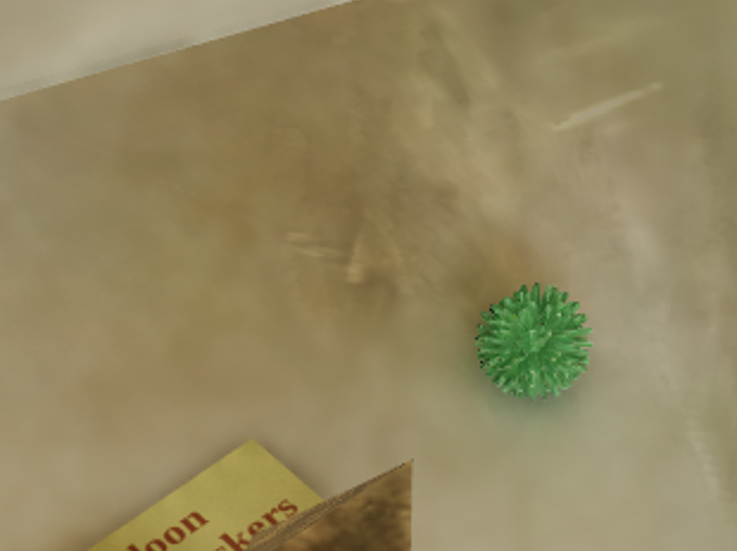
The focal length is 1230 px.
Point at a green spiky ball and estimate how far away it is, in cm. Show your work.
Pixel: (533, 333)
Opposite edges: (487, 377), (577, 310)
Size in the image = √((577 - 487)² + (377 - 310)²) = 112 px
Real size ≈ 3.7 cm
Depth = focal length · real size / size in the image = 1230 · 3.7 / 112 = 40.6 cm
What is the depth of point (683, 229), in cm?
48.1
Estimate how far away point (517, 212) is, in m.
0.477
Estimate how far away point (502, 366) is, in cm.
40.0
